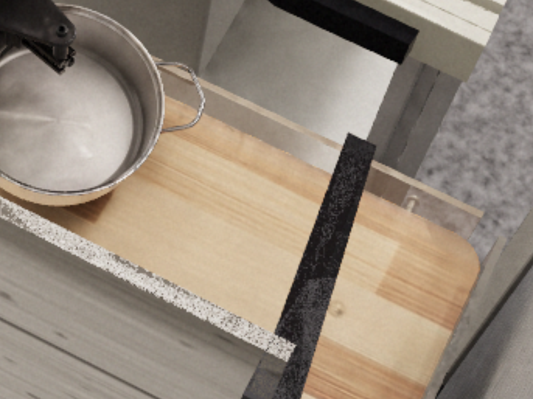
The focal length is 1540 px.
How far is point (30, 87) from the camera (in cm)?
74.5
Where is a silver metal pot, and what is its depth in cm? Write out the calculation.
Location: (67, 157)
Edge pixels: (1, 187), (106, 15)
Size in pixels = √((106 − 1)² + (187 − 15)²) = 202 px
True size ≈ 9.8 cm
Depth = focal length × true size / size in pixels = 1540 × 9.8 / 202 = 74.7 cm
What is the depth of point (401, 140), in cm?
101.0
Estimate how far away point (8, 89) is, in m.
0.74
